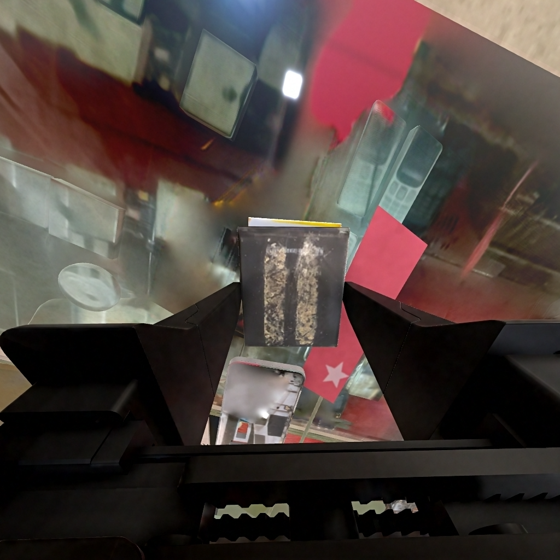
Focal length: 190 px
how far is it the dark grey phone battery at 284,287 to the surface at 111,475
[cm] A rough figure will do.
9
Distance from camera to the surface at 328,264 minus distance to the surface at 111,475: what is it? [cm] A rough figure will do.
7
Distance of the dark grey phone battery at 284,287 from the lens? [cm] A rough figure will do.
11
Please tell me whether the surface at 31,427 or the surface at 283,439 is farther from the camera.
surface at 283,439
